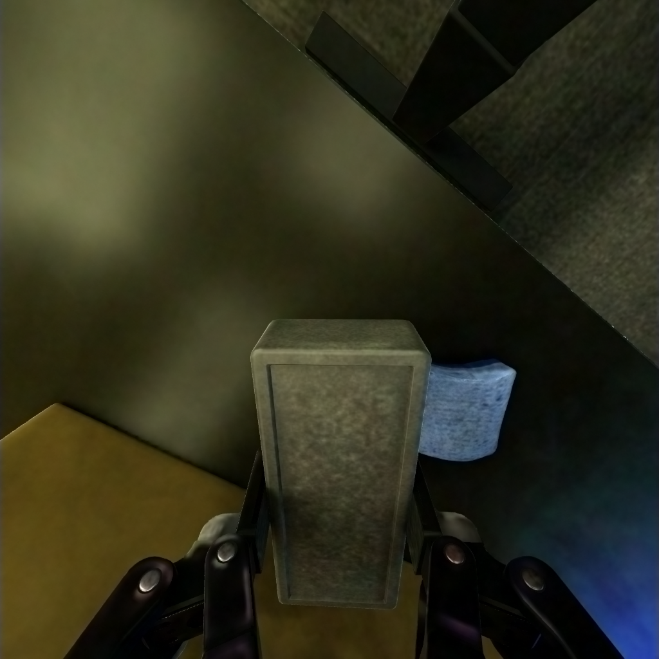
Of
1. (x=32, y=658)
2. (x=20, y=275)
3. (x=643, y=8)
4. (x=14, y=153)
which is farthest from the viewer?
(x=643, y=8)

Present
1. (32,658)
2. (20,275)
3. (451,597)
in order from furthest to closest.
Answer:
1. (20,275)
2. (32,658)
3. (451,597)

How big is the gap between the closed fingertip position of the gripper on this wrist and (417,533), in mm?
45

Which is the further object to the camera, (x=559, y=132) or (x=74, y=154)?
(x=559, y=132)

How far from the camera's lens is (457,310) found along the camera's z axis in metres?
0.184

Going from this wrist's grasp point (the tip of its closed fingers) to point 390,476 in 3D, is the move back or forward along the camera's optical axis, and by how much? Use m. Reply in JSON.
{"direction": "back", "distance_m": 0.030}

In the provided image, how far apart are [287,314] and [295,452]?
4.12 inches

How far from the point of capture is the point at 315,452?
10.1cm

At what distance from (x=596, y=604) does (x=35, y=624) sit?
44.4 cm

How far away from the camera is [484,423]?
7.48 inches

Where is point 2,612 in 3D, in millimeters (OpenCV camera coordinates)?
(-151, 130, 138)

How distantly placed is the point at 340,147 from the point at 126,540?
258mm

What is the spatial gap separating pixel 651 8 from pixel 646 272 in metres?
0.611

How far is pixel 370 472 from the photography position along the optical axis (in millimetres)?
103

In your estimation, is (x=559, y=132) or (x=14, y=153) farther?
(x=559, y=132)

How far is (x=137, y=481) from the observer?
212 millimetres

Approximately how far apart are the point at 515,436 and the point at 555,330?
84mm

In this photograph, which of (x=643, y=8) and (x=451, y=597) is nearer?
(x=451, y=597)

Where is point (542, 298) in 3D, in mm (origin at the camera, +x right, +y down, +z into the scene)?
(126, -19, 178)

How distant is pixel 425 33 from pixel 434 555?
0.975 m

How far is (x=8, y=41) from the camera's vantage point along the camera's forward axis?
0.474 feet

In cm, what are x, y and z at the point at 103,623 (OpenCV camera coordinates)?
(-5.3, 6.9, 7.1)

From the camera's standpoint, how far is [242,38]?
139mm

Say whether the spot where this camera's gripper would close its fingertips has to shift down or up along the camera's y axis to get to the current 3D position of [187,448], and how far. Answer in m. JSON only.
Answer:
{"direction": "down", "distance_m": 0.040}

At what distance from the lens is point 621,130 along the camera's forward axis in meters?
0.738

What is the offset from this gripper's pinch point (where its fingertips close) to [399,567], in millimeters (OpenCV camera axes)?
(25, 40, -13)

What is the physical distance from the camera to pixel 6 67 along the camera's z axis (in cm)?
14.9
